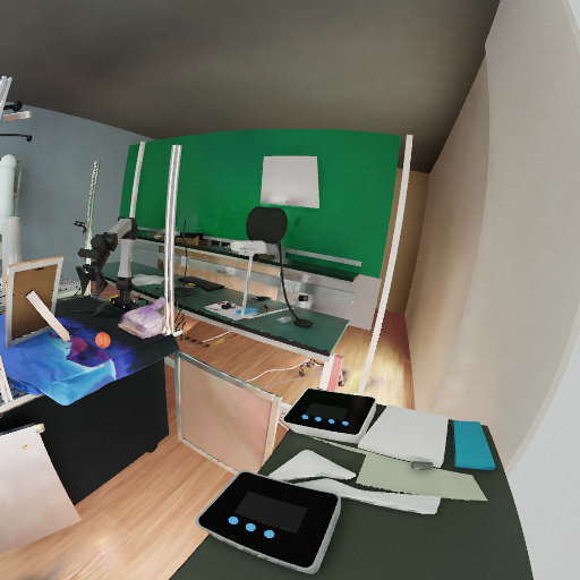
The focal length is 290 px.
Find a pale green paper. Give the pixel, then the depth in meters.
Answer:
[372,474], 0.556 meters

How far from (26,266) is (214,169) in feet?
5.704

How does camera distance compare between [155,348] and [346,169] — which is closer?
[155,348]

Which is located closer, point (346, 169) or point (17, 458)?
point (17, 458)

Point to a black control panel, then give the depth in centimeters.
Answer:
(284, 508), 42.1 centimeters

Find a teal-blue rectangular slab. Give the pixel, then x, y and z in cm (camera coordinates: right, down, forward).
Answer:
[467,438], at (53.1, 44.6, 66.6)

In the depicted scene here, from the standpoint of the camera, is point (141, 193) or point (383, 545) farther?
point (141, 193)

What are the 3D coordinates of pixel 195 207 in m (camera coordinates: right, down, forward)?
(-0.803, -0.697, 2.281)

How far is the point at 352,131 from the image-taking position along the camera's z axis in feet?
5.561

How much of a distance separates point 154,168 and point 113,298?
165.7 centimetres

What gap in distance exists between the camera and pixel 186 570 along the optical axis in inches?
10.86

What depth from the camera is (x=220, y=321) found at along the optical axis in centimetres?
151.5

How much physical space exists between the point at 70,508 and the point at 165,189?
250.8cm

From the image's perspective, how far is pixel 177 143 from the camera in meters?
2.275

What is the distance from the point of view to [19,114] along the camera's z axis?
38.8 cm

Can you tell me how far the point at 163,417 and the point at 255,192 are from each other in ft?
5.346

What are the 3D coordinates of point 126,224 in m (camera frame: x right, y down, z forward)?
(-0.781, -0.311, 1.195)

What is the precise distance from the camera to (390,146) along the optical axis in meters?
1.621

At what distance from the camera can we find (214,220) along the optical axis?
2215 mm

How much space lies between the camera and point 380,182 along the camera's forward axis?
5.544 ft
